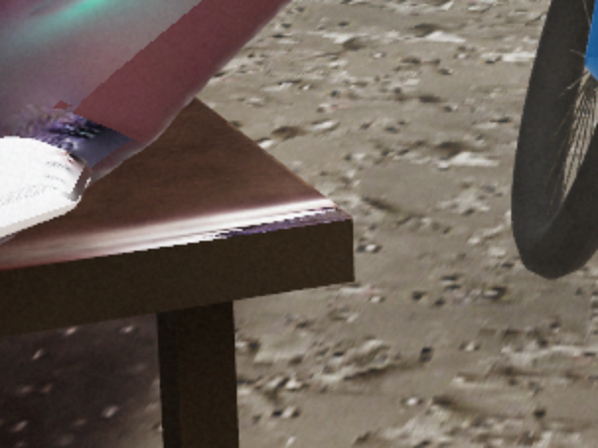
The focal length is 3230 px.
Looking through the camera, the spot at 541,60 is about 290 centimetres away.
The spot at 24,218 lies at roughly 167 centimetres from the camera.
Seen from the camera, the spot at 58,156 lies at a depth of 170 centimetres.
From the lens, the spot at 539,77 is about 289 centimetres away.
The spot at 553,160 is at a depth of 286 centimetres.
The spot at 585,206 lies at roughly 261 centimetres from the camera.
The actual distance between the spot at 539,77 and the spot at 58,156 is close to 125 centimetres.
